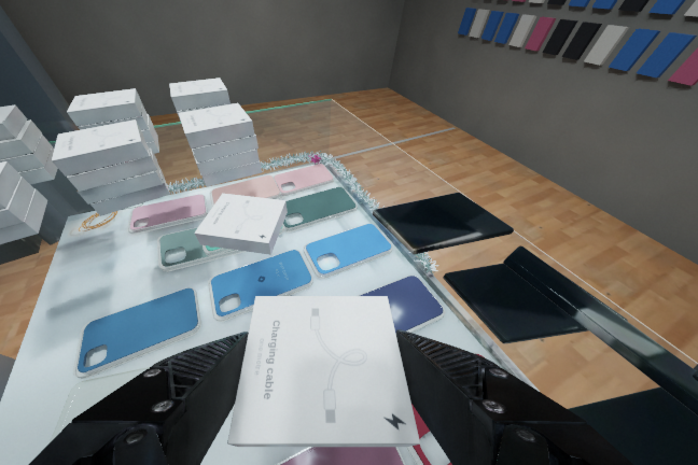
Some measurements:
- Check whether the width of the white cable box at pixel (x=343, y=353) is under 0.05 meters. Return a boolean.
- false
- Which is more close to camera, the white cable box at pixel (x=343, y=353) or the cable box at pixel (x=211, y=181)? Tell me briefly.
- Should be the white cable box.
